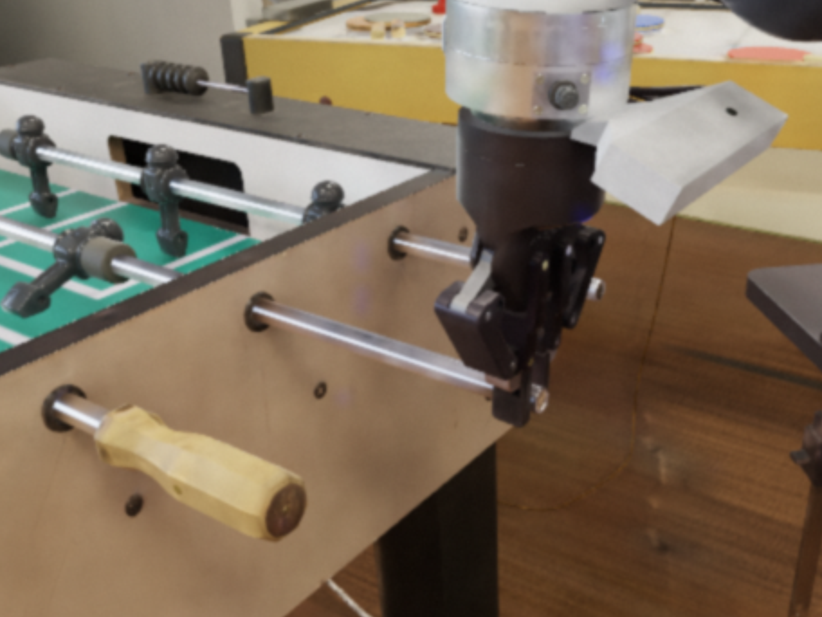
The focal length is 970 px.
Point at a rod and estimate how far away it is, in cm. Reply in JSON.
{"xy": [255, 498], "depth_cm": 44.6}
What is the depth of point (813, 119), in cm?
168.7
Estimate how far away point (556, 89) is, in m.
0.419
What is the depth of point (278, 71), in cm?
196.3
